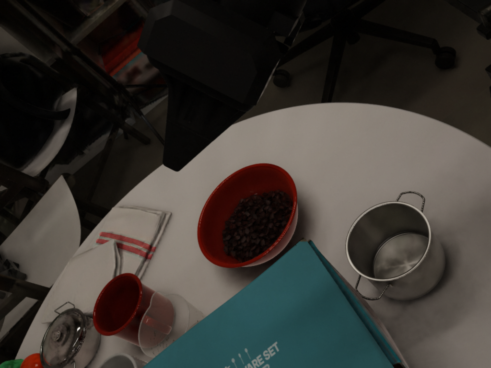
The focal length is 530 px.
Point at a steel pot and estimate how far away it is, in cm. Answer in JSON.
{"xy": [398, 251], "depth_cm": 63.4}
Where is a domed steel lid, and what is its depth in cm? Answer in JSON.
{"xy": [67, 342], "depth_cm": 80.8}
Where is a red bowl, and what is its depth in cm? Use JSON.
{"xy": [264, 175], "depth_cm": 77.0}
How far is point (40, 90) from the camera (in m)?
2.07
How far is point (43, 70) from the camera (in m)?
2.12
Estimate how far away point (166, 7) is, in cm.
23.3
